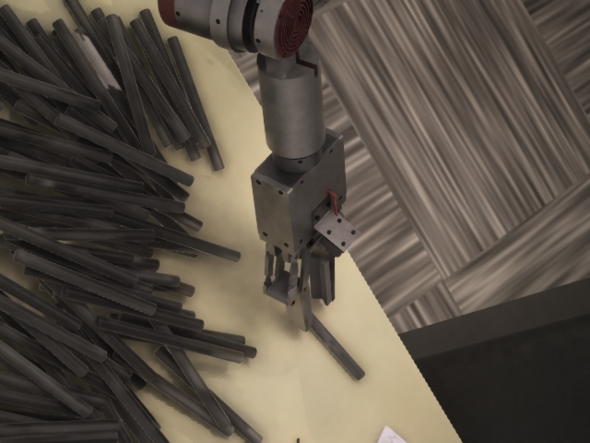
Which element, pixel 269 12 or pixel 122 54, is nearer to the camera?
pixel 269 12

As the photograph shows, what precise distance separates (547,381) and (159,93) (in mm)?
573

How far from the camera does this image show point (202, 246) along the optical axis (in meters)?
1.26

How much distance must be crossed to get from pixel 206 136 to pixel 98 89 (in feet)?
0.39

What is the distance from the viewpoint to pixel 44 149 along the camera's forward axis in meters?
1.22

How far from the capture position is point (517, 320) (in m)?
1.62

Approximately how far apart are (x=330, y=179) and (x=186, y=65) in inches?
8.70

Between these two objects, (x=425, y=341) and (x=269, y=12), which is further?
(x=425, y=341)

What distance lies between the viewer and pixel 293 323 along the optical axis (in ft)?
4.27

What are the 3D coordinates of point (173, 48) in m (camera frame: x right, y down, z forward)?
(-0.117, -0.167, 1.317)

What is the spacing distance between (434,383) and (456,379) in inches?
1.77

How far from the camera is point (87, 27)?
4.180 feet

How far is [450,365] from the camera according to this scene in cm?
166.4

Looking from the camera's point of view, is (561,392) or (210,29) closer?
(210,29)

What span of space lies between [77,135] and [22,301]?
6.57 inches

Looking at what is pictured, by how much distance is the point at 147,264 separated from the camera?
1245mm

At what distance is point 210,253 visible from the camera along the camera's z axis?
49.76 inches

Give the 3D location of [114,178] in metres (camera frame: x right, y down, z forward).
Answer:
(-0.161, -0.038, 1.218)

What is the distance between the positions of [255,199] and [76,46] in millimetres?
229

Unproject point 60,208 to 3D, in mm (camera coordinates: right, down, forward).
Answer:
(-204, -12, 1186)

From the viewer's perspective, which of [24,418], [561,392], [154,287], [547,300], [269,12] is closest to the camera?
[269,12]

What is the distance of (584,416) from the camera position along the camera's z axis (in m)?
1.52

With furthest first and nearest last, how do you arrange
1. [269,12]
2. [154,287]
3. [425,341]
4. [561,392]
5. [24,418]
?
1. [425,341]
2. [561,392]
3. [154,287]
4. [24,418]
5. [269,12]
